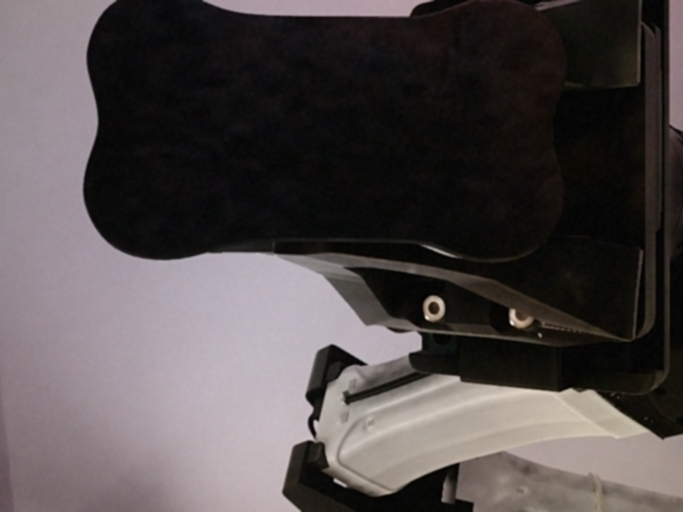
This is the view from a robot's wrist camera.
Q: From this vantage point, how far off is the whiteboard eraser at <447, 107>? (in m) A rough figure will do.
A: 0.12
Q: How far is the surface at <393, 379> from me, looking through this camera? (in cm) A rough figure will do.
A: 41
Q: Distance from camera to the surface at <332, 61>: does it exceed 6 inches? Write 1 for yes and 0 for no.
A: 0
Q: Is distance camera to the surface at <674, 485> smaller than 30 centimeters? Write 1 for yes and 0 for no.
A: 0
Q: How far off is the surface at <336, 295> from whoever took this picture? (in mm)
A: 826
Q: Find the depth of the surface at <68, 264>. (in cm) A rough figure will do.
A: 92
